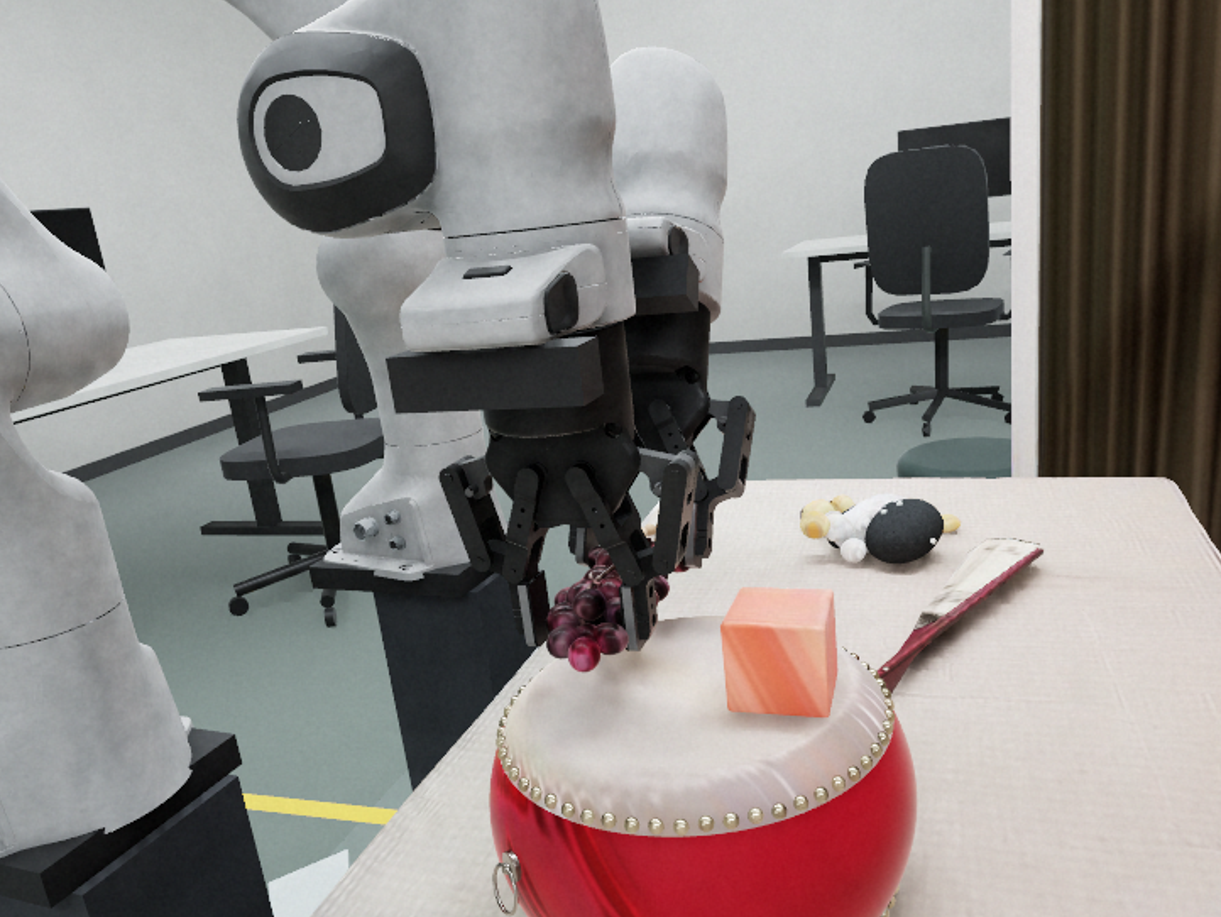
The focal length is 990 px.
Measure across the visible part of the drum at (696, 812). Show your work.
Physical size ≈ 21.8 cm
Endpoints: (489, 812), (916, 812)
Size in the image = 916 - 489 = 427 px
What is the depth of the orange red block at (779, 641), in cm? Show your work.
Physical size ≈ 6.6 cm
Endpoints: (779, 589), (779, 713)
Size in the image = 713 - 589 = 124 px
Distance = focal length * physical size / size in the image = 990 * 6.6 / 124 = 52.7 cm
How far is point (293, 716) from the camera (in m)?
2.290
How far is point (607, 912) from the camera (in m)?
0.460
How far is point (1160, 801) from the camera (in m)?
0.608
